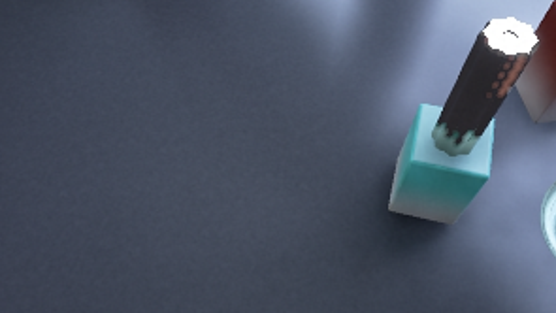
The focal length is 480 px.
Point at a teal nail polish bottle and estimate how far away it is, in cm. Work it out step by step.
Position in the image: (426, 180)
Endpoints: (399, 155), (489, 176)
Size in pixels = sqrt((489 - 399)^2 + (176 - 155)^2) = 92 px
Real size: about 3.4 cm
Depth = focal length * real size / size in pixels = 480 * 3.4 / 92 = 17.7 cm
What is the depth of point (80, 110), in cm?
22.3
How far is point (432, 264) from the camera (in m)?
0.18
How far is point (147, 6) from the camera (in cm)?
25.2
